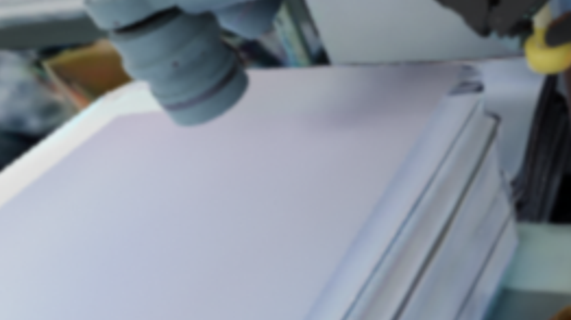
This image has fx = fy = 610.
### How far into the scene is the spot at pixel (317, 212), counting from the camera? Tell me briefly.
Estimated at 45.0 cm.

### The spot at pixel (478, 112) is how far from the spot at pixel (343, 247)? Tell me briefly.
Estimated: 17.4 cm.

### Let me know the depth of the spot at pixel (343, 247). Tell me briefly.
Around 40.9 cm.

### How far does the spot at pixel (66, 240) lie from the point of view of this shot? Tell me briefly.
55.7 cm from the camera.

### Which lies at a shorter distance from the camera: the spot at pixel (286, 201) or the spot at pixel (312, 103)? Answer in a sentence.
The spot at pixel (286, 201) sits closer.

